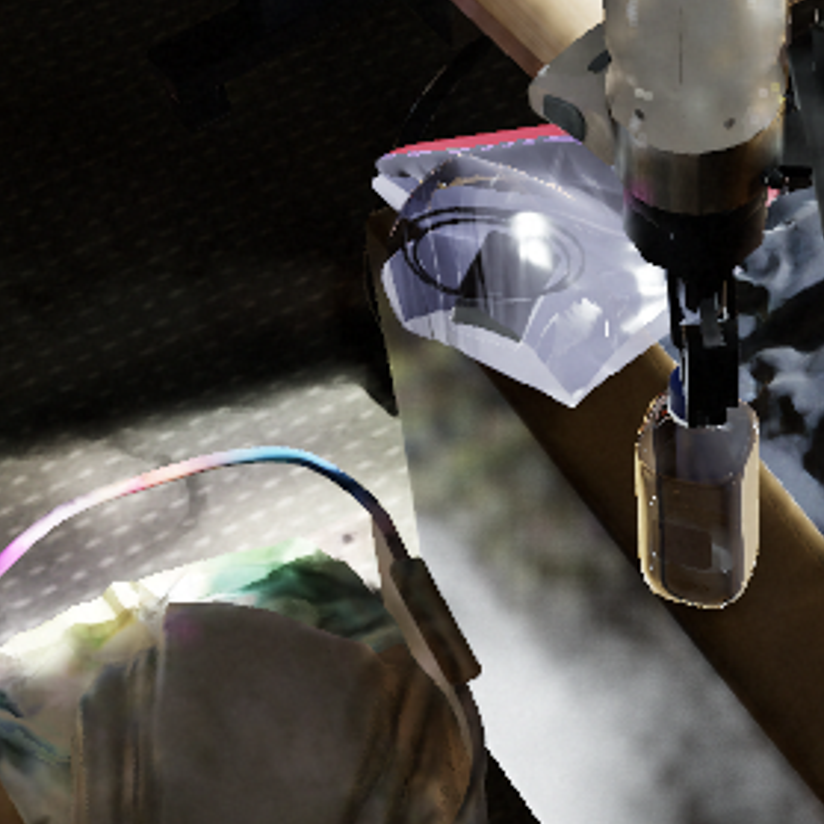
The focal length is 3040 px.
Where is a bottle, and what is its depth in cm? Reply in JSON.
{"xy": [674, 468], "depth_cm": 168.5}
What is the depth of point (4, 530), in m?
2.747
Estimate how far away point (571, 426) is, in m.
1.886
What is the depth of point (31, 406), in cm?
284.1
